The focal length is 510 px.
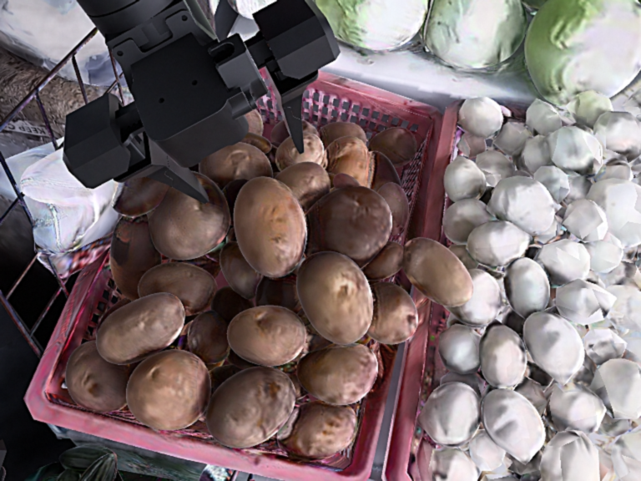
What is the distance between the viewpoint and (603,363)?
42.9 centimetres

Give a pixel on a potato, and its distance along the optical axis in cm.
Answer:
(271, 223), 42.4 cm

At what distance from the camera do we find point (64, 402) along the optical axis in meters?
0.444

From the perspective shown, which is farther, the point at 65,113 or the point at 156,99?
the point at 65,113

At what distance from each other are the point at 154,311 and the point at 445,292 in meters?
0.239

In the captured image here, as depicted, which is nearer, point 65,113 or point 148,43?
point 148,43

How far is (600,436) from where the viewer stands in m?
0.482

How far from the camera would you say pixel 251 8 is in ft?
2.090

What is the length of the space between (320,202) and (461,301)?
0.488 feet

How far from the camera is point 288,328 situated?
0.415 m

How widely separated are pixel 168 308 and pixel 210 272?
91 millimetres

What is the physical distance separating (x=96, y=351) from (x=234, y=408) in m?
0.136

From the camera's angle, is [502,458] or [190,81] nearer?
[190,81]

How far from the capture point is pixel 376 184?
1.869 ft

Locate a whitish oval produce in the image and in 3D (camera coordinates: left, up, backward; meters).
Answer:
(486, 250), at (-0.150, -0.009, -0.466)

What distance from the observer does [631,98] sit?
602 mm

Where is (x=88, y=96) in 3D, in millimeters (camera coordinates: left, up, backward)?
(245, 152, -543)

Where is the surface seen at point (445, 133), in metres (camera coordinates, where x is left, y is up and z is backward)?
(-0.143, 0.123, -0.588)

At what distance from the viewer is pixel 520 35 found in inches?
24.15
